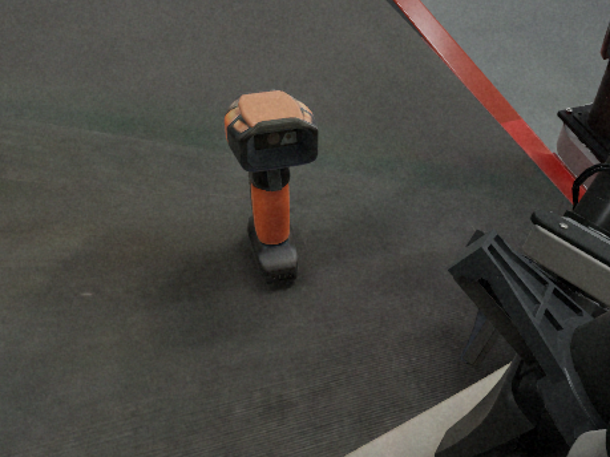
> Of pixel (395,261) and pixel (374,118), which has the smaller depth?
Looks like pixel (395,261).
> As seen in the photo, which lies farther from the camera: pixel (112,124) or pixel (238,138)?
It's pixel (112,124).
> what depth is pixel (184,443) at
49.4cm, roughly.
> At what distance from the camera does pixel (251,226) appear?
Approximately 60.9cm.
